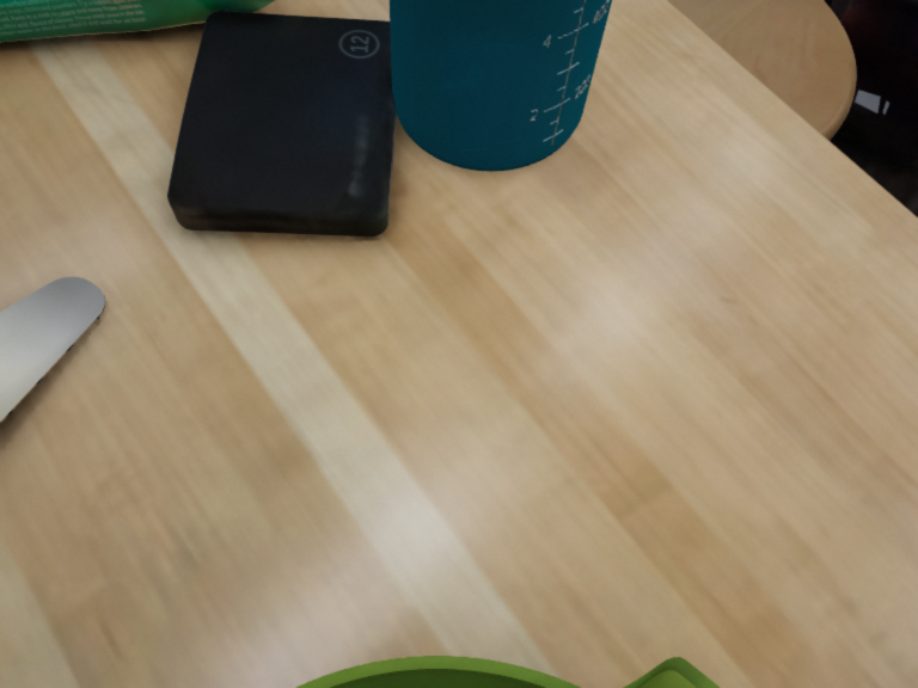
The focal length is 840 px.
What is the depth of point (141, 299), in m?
0.351
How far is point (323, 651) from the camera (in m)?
0.291
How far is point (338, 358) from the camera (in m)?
0.342
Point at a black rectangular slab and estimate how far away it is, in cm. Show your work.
Location: (273, 111)
Edge pixels: (181, 118), (395, 132)
Apparent size = √((395 − 181)² + (132 − 118)²) = 214 px
Actual size ≈ 9.4 cm
Depth = focal length × actual size ÷ apparent size = 840 × 9.4 ÷ 214 = 36.9 cm
